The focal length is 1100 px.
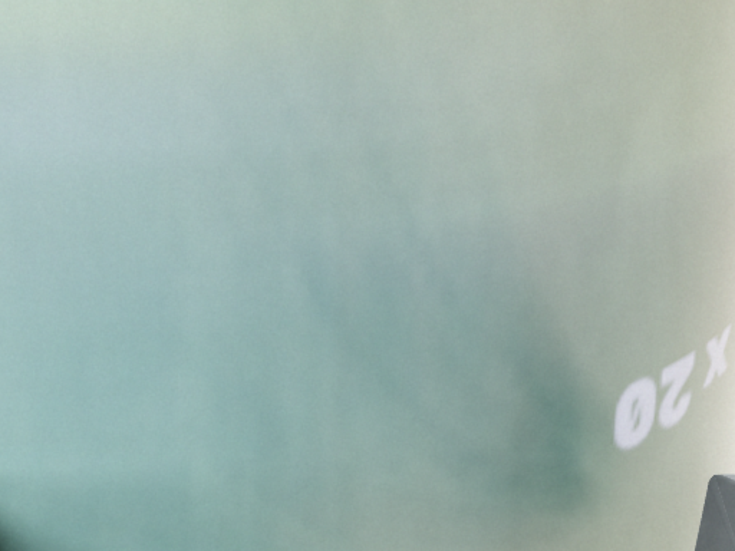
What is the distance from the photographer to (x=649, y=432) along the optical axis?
140 millimetres

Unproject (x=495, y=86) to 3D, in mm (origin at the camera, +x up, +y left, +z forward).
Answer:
(18, -12, 111)

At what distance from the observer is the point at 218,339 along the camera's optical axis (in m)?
0.113

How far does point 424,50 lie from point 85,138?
33 millimetres

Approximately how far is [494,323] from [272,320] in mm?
25

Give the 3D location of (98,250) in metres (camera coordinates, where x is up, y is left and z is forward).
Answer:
(0.003, 0.027, 0.109)

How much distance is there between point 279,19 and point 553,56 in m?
0.028

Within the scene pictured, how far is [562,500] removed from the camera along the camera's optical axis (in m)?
0.133

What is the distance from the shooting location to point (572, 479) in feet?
0.437

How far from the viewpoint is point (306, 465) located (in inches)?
4.70

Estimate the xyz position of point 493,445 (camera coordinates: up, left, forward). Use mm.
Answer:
(-19, -14, 126)

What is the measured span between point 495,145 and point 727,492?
0.049 meters

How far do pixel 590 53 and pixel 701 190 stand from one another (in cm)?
2.7

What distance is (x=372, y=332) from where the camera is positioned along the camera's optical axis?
0.115 metres

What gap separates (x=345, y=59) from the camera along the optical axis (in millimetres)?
105

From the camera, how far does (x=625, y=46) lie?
118 mm

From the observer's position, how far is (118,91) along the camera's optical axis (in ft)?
0.340

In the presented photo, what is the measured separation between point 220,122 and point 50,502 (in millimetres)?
48
